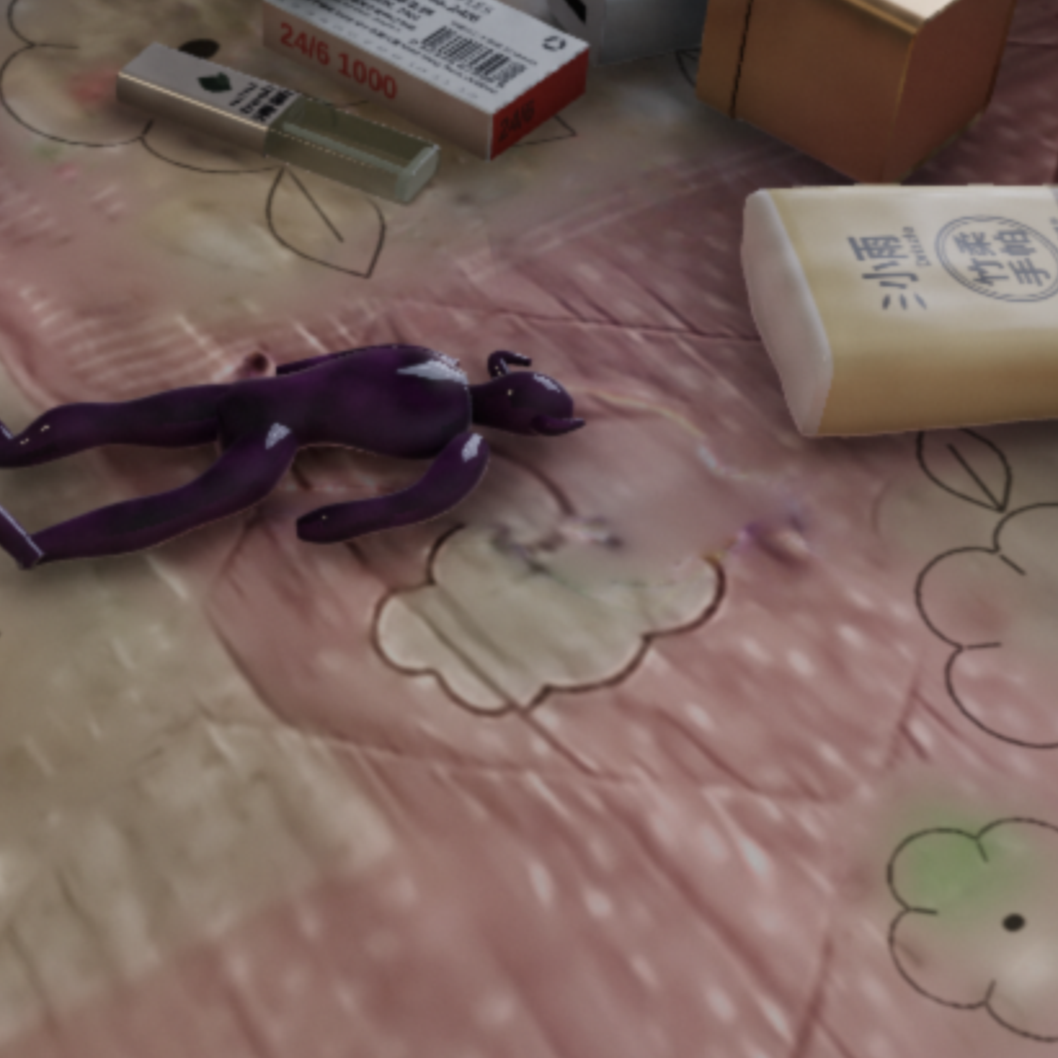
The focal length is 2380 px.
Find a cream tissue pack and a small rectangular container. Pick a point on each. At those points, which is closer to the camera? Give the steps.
Cream tissue pack: at (845, 331), depth ≈ 45.6 cm
Small rectangular container: at (359, 143), depth ≈ 52.2 cm
Depths: 45.6 < 52.2
Closer: cream tissue pack
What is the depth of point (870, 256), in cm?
47.1
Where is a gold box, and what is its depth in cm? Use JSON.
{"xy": [834, 50], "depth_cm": 51.0}
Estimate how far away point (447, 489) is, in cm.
44.3
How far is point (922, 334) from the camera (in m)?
0.455
